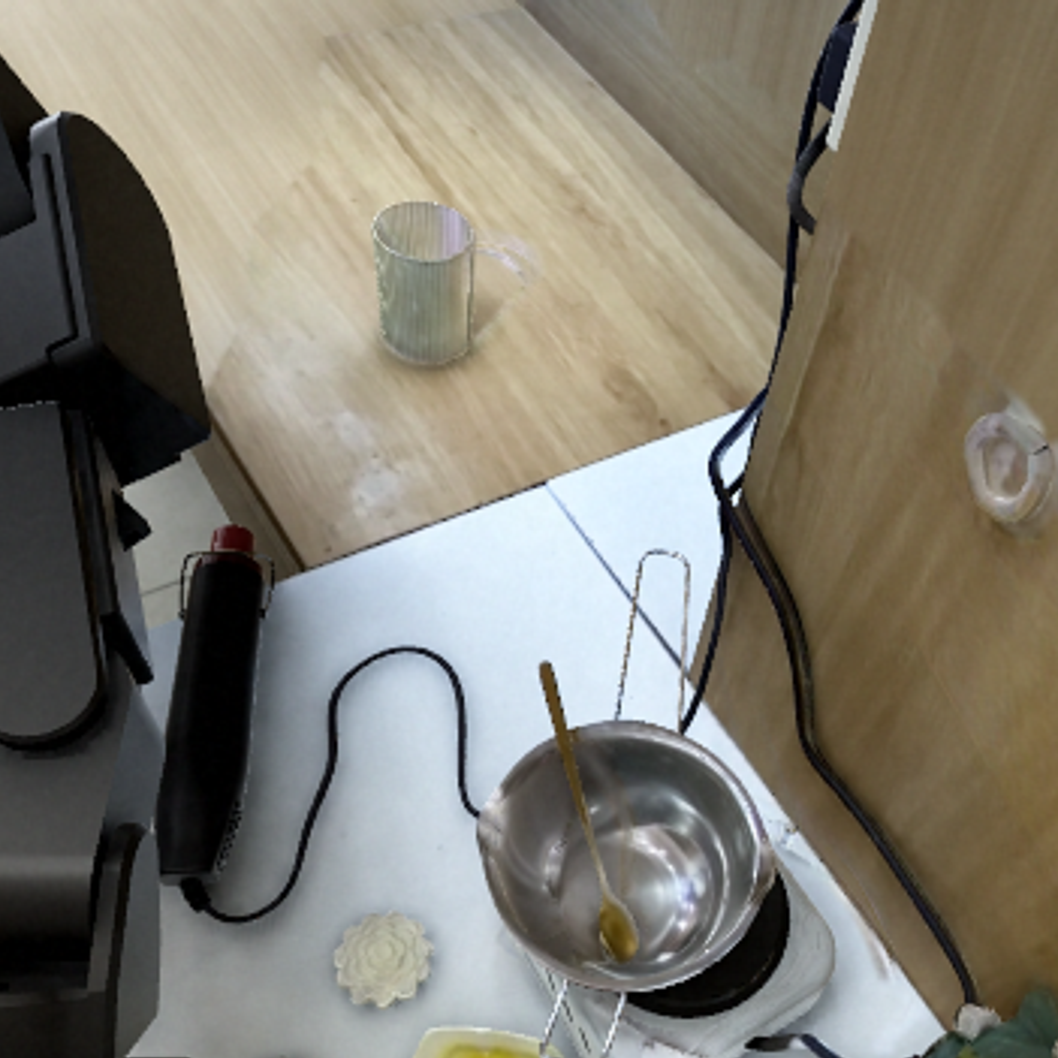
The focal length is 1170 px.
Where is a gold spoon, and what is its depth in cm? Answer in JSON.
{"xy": [622, 947], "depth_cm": 54.9}
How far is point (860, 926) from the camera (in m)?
0.649
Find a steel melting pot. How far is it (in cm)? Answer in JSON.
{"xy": [664, 800], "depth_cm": 58.1}
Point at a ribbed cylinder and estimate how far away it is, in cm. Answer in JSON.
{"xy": [420, 251], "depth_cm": 85.9}
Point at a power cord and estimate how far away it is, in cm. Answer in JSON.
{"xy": [957, 960], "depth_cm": 57.8}
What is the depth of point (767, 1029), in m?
0.580
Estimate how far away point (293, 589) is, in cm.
72.4
